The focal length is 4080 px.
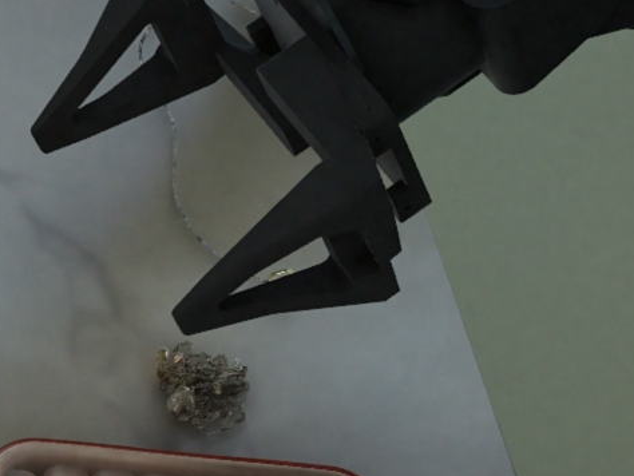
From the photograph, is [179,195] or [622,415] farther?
[622,415]

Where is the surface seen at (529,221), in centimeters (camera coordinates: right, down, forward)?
(13.8, -1.1, 264.5)

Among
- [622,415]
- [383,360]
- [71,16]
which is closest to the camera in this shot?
[383,360]

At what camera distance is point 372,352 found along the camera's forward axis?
5.086 ft

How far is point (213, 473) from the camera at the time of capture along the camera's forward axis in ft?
4.783

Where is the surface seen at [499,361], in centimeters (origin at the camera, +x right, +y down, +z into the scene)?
(11.5, 7.8, 256.0)

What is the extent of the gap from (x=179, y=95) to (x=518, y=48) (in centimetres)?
13.7

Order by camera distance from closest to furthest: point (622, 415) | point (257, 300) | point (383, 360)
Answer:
point (257, 300) → point (383, 360) → point (622, 415)

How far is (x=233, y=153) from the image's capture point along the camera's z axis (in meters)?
1.616

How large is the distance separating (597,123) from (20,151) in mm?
1146

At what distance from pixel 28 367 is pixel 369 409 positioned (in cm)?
12.9

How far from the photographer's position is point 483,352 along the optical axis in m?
2.565

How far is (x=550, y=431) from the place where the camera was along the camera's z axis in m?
2.525

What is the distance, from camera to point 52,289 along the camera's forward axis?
1.558 meters

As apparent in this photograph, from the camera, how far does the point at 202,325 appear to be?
142.5 centimetres

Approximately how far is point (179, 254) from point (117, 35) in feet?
0.450

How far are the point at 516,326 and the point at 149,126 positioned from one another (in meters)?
0.984

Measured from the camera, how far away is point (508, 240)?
2.632 meters

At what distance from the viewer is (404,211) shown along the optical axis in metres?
1.452

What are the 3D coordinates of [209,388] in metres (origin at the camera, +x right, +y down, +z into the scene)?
(-0.040, 0.056, 1.528)

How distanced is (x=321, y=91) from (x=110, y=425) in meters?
0.172

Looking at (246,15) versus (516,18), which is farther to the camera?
(246,15)
